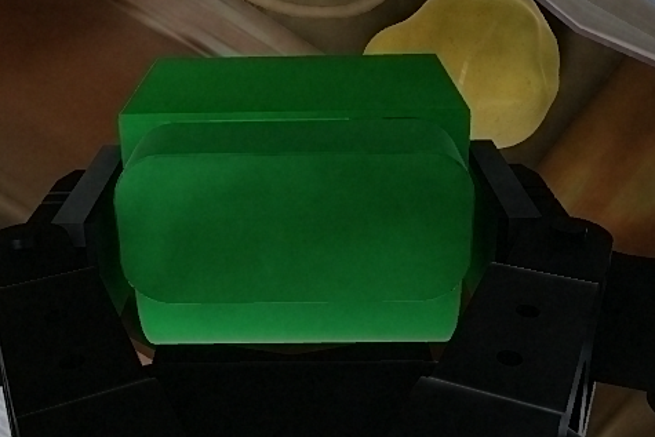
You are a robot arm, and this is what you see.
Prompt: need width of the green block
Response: I'd say 5.7 centimetres.

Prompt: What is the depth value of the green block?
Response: Somewhere near 12.7 centimetres.

